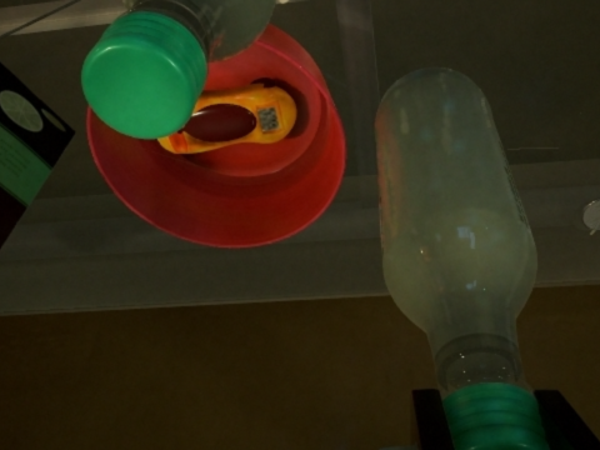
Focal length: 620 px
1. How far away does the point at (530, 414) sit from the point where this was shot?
approx. 14.3 cm
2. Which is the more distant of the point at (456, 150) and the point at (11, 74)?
the point at (11, 74)
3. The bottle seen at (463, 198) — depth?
approx. 18.4 cm
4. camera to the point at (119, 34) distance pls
approx. 13.9 cm
